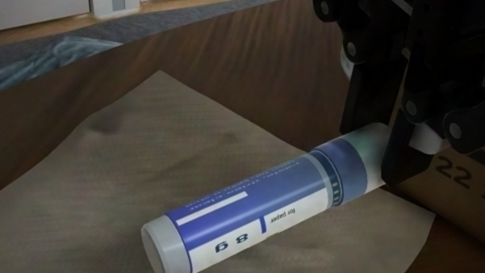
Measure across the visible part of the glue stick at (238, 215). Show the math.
Actual span ~ 7.2 cm
Endpoints: (148, 258), (336, 170)
Apparent span = sqrt((336 - 148)**2 + (258 - 170)**2) = 208 px
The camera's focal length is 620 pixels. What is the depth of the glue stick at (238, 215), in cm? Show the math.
Distance from the camera = focal length * actual span / apparent span = 620 * 7.2 / 208 = 21.5 cm
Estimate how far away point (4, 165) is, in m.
0.31
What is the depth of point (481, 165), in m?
0.27
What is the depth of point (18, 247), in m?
0.26
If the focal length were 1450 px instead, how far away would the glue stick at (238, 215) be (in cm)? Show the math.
Distance from the camera = focal length * actual span / apparent span = 1450 * 7.2 / 208 = 50.2 cm
